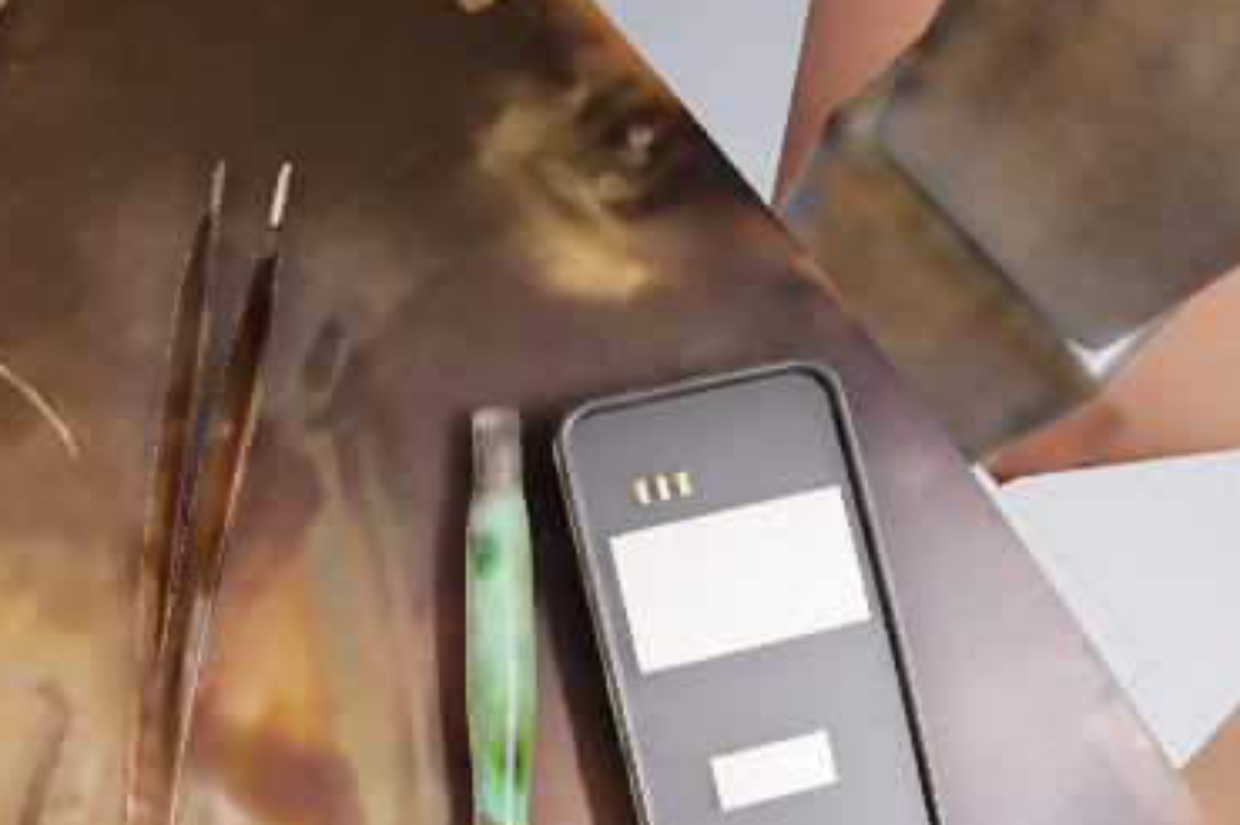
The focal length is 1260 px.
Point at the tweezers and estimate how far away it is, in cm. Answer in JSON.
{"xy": [175, 662], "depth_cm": 21.1}
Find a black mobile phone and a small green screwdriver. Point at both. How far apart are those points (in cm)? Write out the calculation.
Black mobile phone: pixel (732, 729), depth ~ 20.4 cm
Small green screwdriver: pixel (487, 531), depth ~ 20.6 cm
Difference across the image ~ 5.2 cm
Depth difference = 20.6 - 20.4 = 0.2 cm
Total distance = sqrt(difference across the image**2 + depth difference**2) = sqrt(5.2**2 + 0.2**2) = 5.2 cm
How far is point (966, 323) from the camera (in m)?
0.364
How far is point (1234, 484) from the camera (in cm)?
92.0
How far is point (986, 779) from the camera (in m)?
0.212
